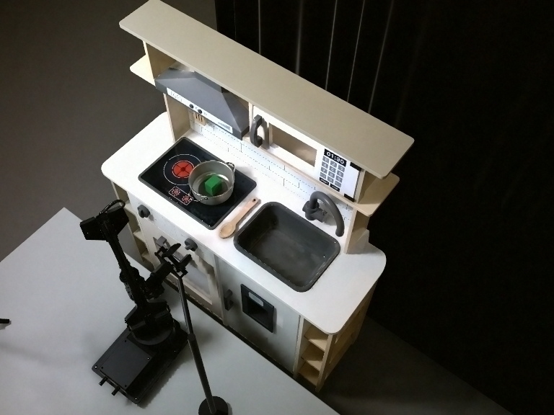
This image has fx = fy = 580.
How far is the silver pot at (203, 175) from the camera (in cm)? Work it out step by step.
Real span ≈ 12.6 cm
Edges: (209, 205), (212, 160)
Apparent span = sqrt((212 - 209)^2 + (205 - 160)^2) = 45 px
Depth = focal length * real span / apparent span = 580 * 12.6 / 45 = 162.4 cm
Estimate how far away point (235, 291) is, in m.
1.62
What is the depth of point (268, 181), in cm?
160.6
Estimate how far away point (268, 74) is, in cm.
127.0
